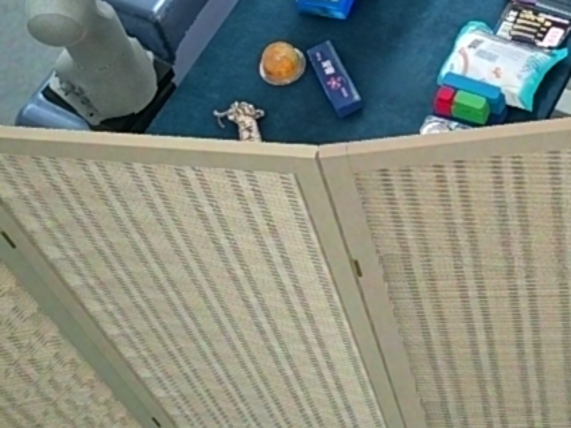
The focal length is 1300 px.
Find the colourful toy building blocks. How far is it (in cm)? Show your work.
Location: (476, 94)
Edge pixels: (437, 92), (507, 112)
Apparent size = √((507 − 437)² + (112 − 92)²) = 73 px
Physical size ≈ 14.0 cm
Distance from the camera = focal length × physical size ÷ apparent size = 1300 × 14.0 ÷ 73 = 249.3 cm
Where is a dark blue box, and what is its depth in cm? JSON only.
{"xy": [334, 76], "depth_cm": 250.3}
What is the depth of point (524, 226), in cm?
144.3
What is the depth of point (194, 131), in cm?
250.3
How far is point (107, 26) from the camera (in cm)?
234.5
